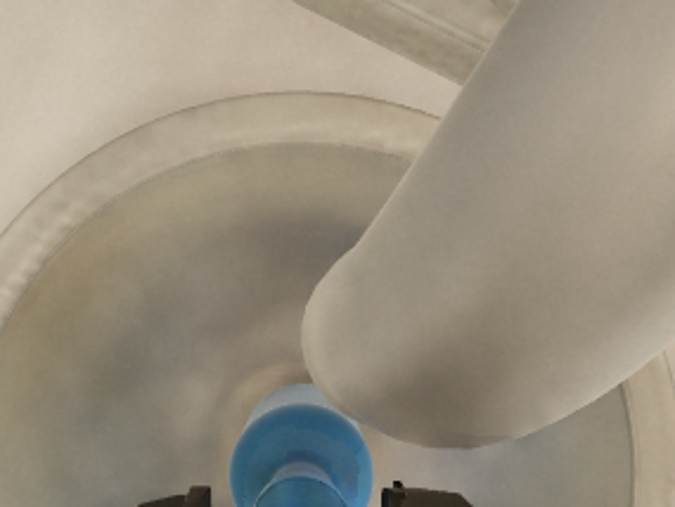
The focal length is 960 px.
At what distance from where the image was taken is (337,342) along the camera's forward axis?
7.3 centimetres

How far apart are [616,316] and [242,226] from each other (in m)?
0.187

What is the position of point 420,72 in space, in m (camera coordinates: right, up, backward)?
(0.017, 0.037, -0.207)

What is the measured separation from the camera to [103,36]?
20.5cm

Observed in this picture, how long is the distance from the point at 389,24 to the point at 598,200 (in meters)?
0.156

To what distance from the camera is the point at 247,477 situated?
0.638 ft

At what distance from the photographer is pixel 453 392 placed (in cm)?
6.1

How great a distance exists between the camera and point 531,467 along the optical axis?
23.7 cm

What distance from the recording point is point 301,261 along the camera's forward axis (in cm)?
24.6

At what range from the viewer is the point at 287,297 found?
0.829 feet

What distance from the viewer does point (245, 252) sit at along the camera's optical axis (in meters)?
0.242

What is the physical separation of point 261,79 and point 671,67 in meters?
0.166

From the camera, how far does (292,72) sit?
20.6 cm

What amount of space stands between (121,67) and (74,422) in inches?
3.47

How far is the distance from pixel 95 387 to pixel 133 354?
13 millimetres

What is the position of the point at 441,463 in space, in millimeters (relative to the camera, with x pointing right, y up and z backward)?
(28, -56, -254)

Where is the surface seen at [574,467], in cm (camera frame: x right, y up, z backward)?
(5.6, -5.1, -22.5)
